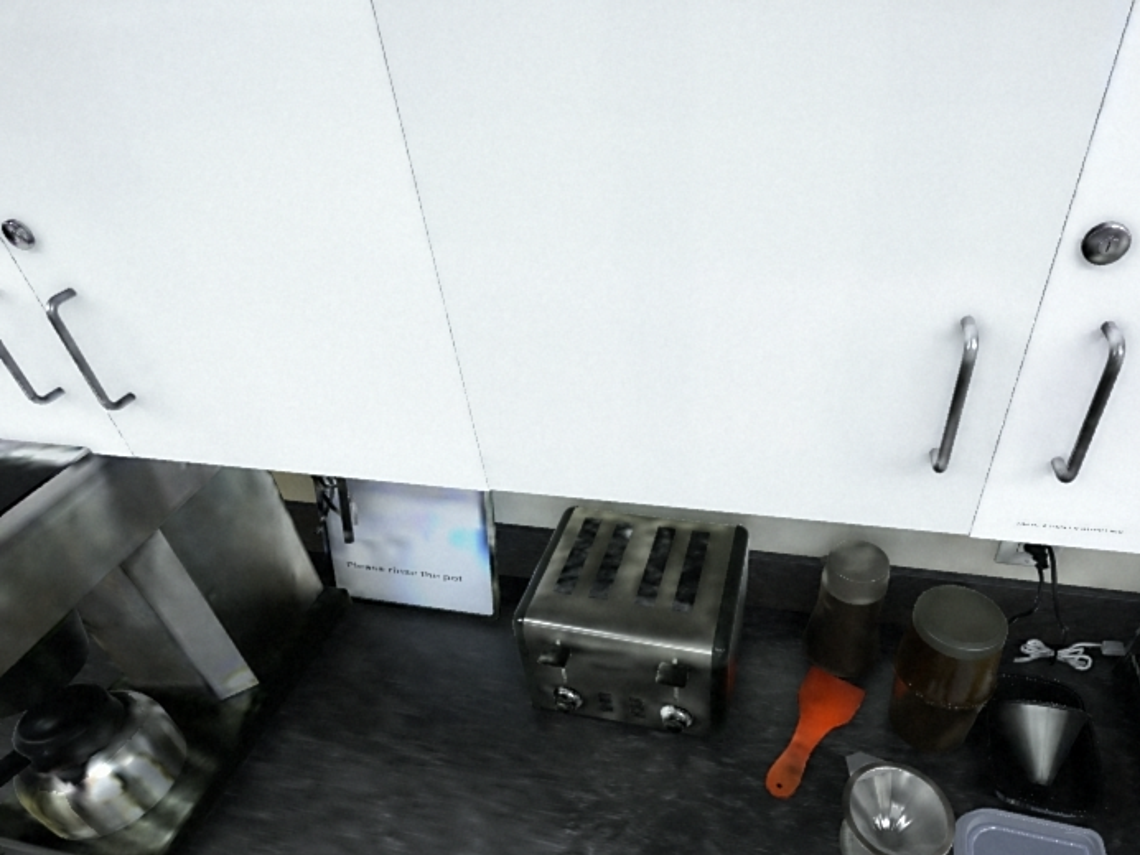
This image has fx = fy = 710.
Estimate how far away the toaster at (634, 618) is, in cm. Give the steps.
Real size ≈ 27.5 cm
Edge pixels: (520, 600), (740, 635)
Size in pixels = sqrt((740 - 520)^2 + (635 - 600)^2) = 223 px
Depth = focal length * real size / size in pixels = 710 * 27.5 / 223 = 87.6 cm
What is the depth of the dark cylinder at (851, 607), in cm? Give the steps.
Real size ≈ 8.3 cm
Edge pixels: (815, 604), (879, 611)
Size in pixels = sqrt((879 - 815)^2 + (611 - 604)^2) = 64 px
Depth = focal length * real size / size in pixels = 710 * 8.3 / 64 = 92.1 cm
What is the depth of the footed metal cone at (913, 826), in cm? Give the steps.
Real size ≈ 11.2 cm
Edge pixels: (843, 821), (955, 830)
Size in pixels = sqrt((955 - 843)^2 + (830 - 821)^2) = 112 px
Depth = focal length * real size / size in pixels = 710 * 11.2 / 112 = 71.0 cm
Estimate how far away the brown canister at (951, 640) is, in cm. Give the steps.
Real size ≈ 14.0 cm
Edge pixels: (935, 706), (965, 588)
Size in pixels = sqrt((965 - 935)^2 + (706 - 588)^2) = 122 px
Depth = focal length * real size / size in pixels = 710 * 14.0 / 122 = 81.5 cm
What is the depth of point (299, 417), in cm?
63.0
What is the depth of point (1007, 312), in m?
0.439
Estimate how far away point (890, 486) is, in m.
0.536
